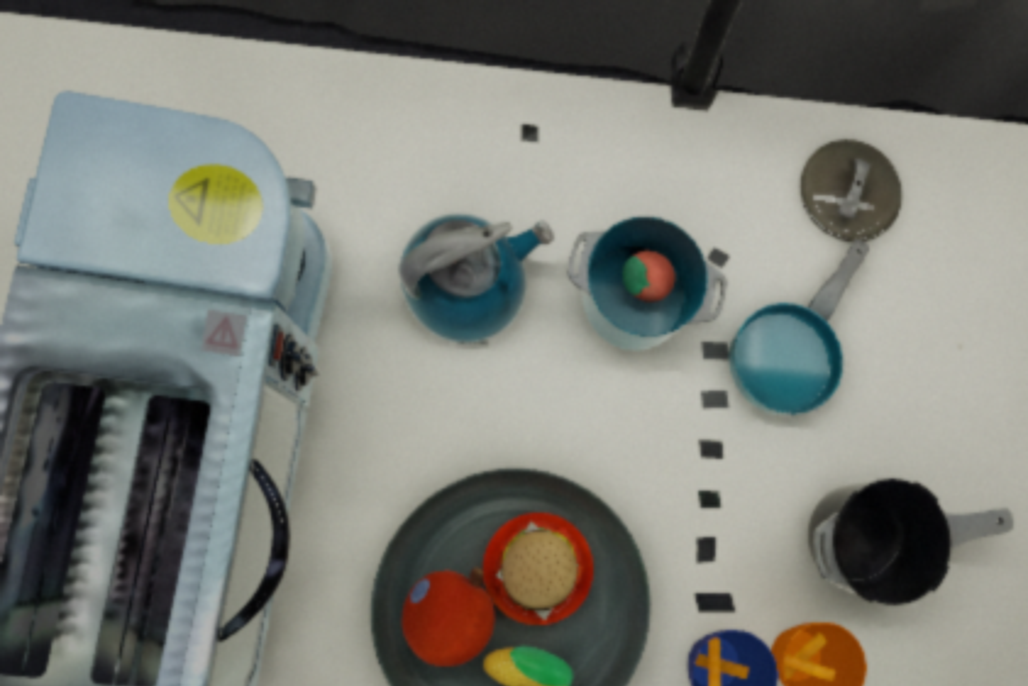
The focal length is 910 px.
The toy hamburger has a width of 7.6 cm.
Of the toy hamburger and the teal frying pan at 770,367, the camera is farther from the teal frying pan.
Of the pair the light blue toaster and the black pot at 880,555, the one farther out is the black pot.
